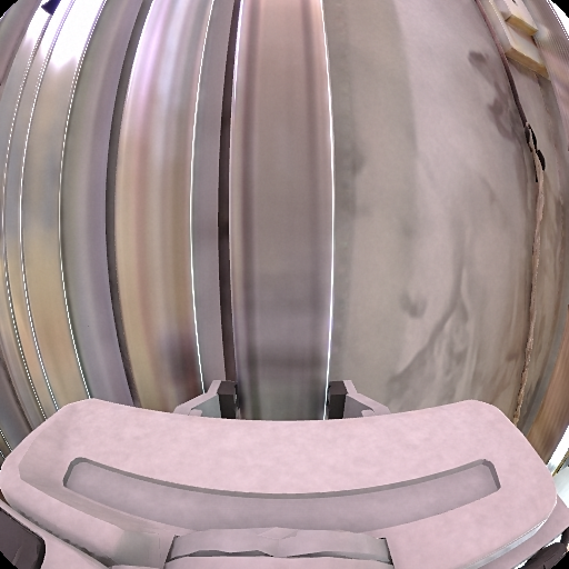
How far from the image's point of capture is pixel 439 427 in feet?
0.27

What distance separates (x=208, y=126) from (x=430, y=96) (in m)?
0.17

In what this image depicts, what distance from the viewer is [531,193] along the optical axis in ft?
0.53

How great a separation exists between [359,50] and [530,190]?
0.19 metres

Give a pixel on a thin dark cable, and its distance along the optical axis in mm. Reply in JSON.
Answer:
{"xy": [517, 101], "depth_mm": 141}

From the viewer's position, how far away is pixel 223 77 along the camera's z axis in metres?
0.15

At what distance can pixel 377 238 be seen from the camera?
17.3 centimetres

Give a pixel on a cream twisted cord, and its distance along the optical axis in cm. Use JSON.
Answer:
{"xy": [539, 211], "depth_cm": 15.5}

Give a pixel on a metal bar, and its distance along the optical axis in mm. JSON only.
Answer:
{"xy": [288, 216], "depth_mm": 121}

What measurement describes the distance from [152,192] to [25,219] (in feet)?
0.38

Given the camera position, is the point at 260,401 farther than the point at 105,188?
No

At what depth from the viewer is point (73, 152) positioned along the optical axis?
12.2 centimetres

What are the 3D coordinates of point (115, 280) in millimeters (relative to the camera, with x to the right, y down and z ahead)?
(-131, -3, 180)

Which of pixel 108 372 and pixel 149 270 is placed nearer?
pixel 149 270

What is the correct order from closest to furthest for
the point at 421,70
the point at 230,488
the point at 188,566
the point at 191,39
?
the point at 188,566, the point at 230,488, the point at 191,39, the point at 421,70

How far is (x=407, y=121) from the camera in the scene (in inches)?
6.19

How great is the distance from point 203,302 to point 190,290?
17 mm

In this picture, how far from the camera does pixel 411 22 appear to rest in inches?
5.38

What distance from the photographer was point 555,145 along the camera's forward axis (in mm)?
151

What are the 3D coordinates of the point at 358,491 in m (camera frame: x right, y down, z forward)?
(0.022, 0.061, 0.061)
